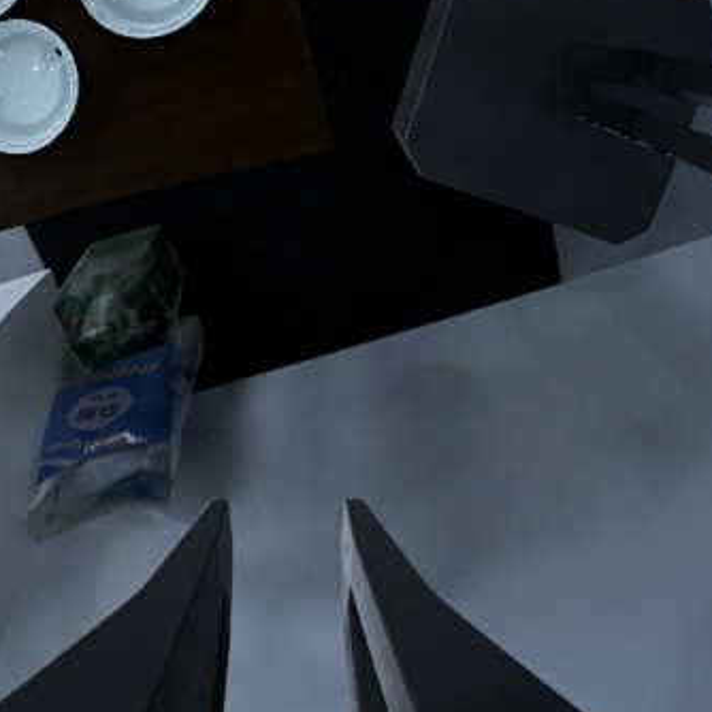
Operator: Give the depth of the blue printed bag at [126, 423] relative to the camera.
(A) 66.6 cm
(B) 117.8 cm
Robot: B
Operator: Give the depth of the spot at [693, 20] relative to the camera.
(A) 74.6 cm
(B) 107.0 cm
Robot: B
Operator: Give the depth of the spot at [570, 152] relative to the camera.
(A) 121.2 cm
(B) 222.8 cm
Robot: A
